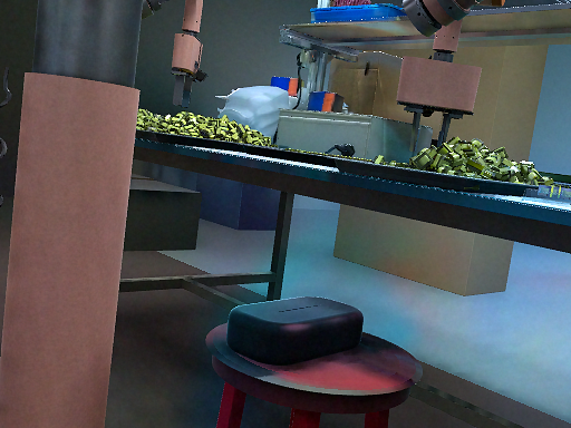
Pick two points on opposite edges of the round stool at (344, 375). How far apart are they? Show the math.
True size ≈ 29.6 cm
Opposite edges: (218, 375), (422, 375)
Apparent size = 422 - 218 = 204 px
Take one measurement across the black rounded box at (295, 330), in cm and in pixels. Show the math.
True size ≈ 22.0 cm
Opposite edges: (226, 340), (363, 321)
Apparent size = sqrt((363 - 226)^2 + (340 - 321)^2) = 138 px
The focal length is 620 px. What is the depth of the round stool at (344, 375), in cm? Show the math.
Distance = focal length * true size / apparent size = 620 * 29.6 / 204 = 90.0 cm
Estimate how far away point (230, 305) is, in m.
2.219
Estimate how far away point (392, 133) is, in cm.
166.0
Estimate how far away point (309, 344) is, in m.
0.883
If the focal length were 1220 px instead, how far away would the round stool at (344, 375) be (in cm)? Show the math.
Distance = focal length * true size / apparent size = 1220 * 29.6 / 204 = 177.0 cm
